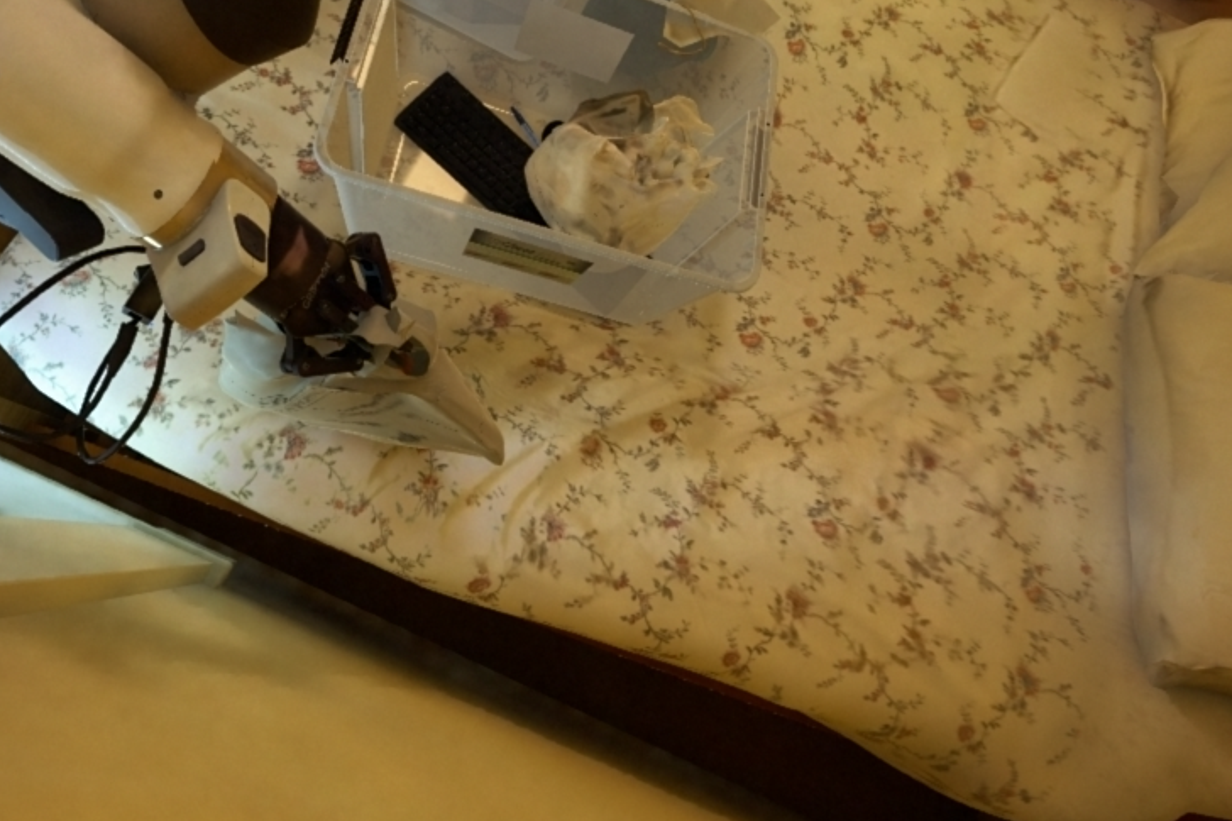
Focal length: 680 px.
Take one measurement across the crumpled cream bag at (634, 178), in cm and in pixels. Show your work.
Actual size ~ 23.3 cm
Opposite edges: (575, 110), (678, 228)
Size in pixels = sqrt((678 - 575)**2 + (228 - 110)**2) = 157 px
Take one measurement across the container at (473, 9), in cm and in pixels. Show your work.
Actual size ~ 55.2 cm
Opposite edges: (331, 59), (766, 204)
Size in pixels = sqrt((766 - 331)**2 + (204 - 59)**2) = 459 px
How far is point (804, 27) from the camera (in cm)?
123.1
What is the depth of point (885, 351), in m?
1.100
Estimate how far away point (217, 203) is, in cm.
40.7
